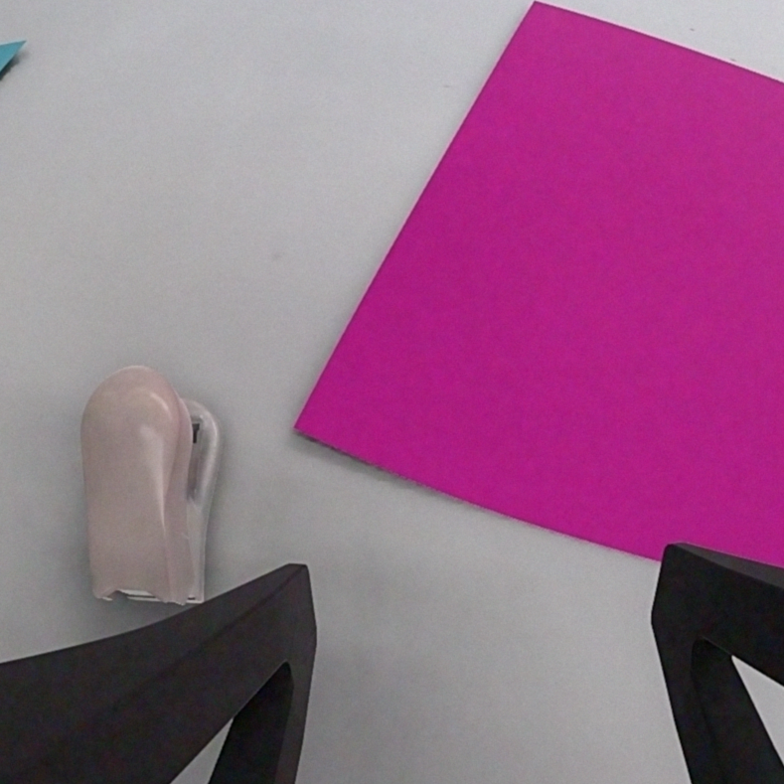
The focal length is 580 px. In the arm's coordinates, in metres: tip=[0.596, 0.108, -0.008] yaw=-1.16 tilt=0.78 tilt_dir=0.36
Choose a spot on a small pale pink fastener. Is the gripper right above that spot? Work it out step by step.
Small pale pink fastener: at (129, 468)
Going straight down, the gripper lands at: (453, 633)
Gap right in the picture ≈ -0.077 m
Gap up in the picture ≈ 0.029 m
Picture right, in the arm's axes = (cos(yaw), sin(yaw)) = (cos(-1.16), sin(-1.16)) = (0.399, -0.917)
Picture up, in the arm's axes = (-sin(yaw), cos(yaw)) = (0.917, 0.399)
Move = gap right * picture right + gap up * picture up = -0.077 * (0.399, -0.917) + 0.029 * (0.917, 0.399) = (-0.004, 0.082) m
Target = tip + move = (0.596, 0.108) + (-0.004, 0.082) = (0.592, 0.190) m
Length of the move = sqrt((-0.004)^2 + 0.082^2) = 0.082 m
Lined up (within 0.02 m)? 0.082 >= 0.02, so no
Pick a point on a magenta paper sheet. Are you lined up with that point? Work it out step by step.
Magenta paper sheet: at (733, 301)
Going straight down, the gripper lands at: (453, 633)
Gap right in the picture ≈ 0.108 m
Gap up in the picture ≈ 0.109 m
Picture right, in the arm's axes = (cos(yaw), sin(yaw)) = (cos(-1.16), sin(-1.16)) = (0.399, -0.917)
Picture up, in the arm's axes = (-sin(yaw), cos(yaw)) = (0.917, 0.399)
Move = gap right * picture right + gap up * picture up = 0.108 * (0.399, -0.917) + 0.109 * (0.917, 0.399) = (0.143, -0.056) m
Target = tip + move = (0.596, 0.108) + (0.143, -0.056) = (0.739, 0.052) m
Length of the move = sqrt(0.143^2 + (-0.056)^2) = 0.154 m
Lined up (within 0.02 m)? 0.154 >= 0.02, so no
